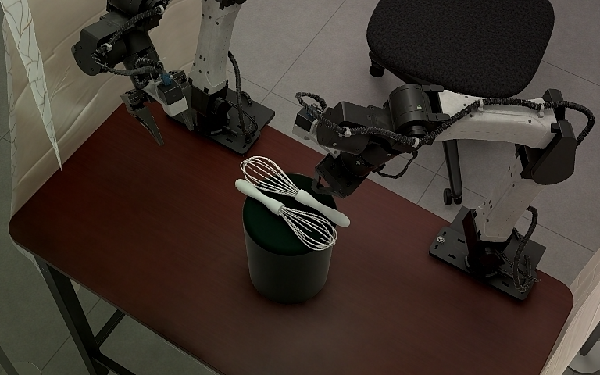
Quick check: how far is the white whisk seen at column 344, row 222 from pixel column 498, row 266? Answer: 0.35m.
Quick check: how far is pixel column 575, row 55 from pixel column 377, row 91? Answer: 0.69m.
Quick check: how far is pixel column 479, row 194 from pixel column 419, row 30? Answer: 0.58m.
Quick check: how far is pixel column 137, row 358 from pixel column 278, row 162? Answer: 0.84m.
